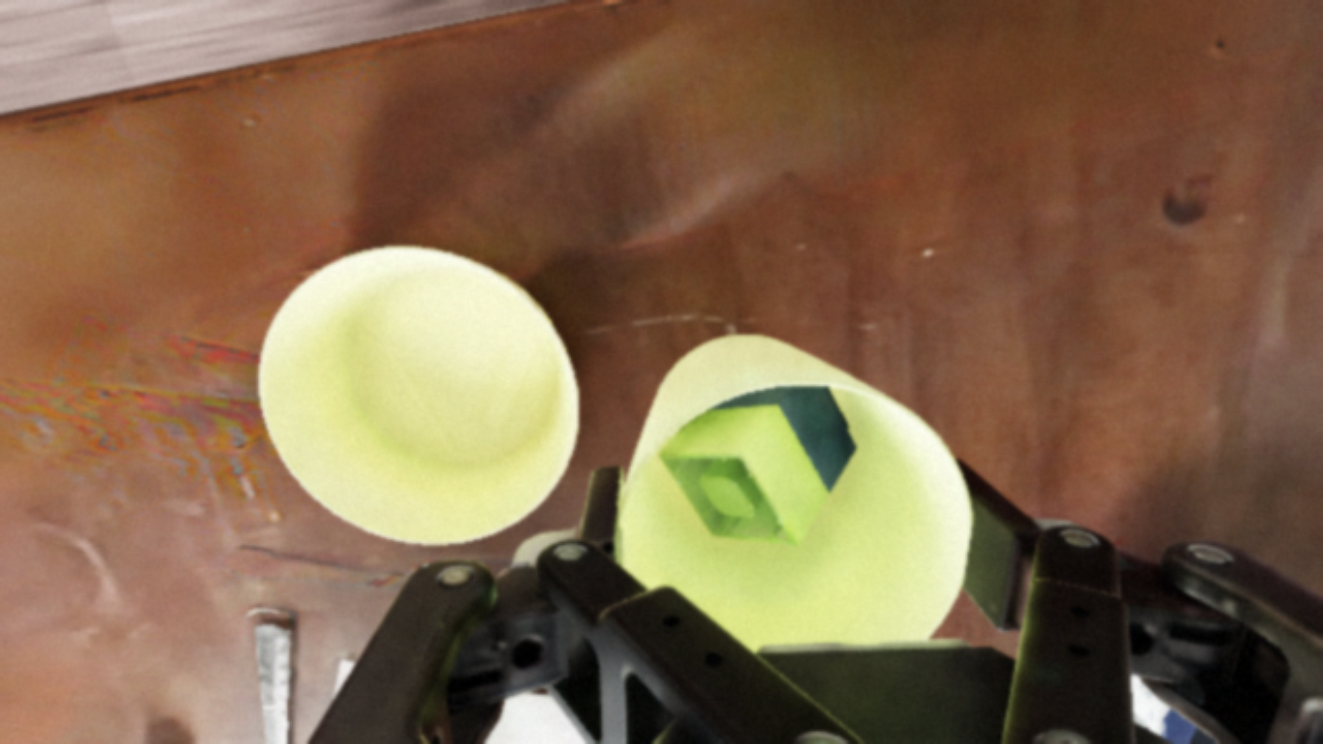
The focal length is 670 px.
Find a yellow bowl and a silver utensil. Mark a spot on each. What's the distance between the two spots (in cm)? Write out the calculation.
Yellow bowl: at (439, 362), depth ≈ 29.6 cm
Silver utensil: at (271, 670), depth ≈ 34.5 cm
Offset in the image plane ≈ 18.8 cm
Depth offset = 34.5 - 29.6 = 4.9 cm
Distance = sqrt(offset in the image plane^2 + depth offset^2) = sqrt(18.8^2 + 4.9^2) = 19.4 cm
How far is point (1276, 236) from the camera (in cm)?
28.7
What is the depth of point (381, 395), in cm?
30.1
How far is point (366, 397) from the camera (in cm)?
30.1
